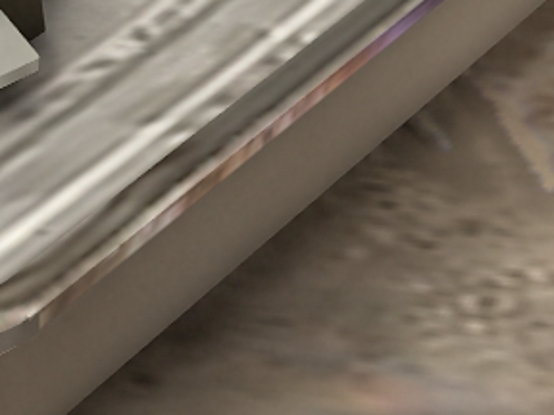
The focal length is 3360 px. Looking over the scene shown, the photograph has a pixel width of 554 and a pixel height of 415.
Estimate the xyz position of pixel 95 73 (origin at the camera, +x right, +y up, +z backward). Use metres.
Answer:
(-0.032, 0.023, -0.587)

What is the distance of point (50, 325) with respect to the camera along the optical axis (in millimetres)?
458

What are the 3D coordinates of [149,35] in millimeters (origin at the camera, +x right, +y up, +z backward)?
(-23, 31, -602)

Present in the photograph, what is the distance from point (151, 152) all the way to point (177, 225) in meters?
0.074

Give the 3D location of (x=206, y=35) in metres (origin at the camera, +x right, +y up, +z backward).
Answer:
(-0.013, 0.031, -0.602)

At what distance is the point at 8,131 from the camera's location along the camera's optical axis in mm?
567

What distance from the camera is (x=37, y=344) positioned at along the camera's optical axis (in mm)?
457

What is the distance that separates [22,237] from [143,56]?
7.1 centimetres

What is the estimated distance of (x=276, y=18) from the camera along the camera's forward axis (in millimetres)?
609

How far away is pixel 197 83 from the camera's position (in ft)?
1.916

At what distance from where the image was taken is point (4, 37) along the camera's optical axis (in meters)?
0.571

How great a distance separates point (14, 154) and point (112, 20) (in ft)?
0.186

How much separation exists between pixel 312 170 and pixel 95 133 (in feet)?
0.160

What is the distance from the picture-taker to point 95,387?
0.489 m

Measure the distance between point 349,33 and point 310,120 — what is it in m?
0.020

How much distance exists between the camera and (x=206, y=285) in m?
0.514

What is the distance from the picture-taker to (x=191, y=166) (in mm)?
466

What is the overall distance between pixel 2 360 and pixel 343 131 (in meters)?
0.108
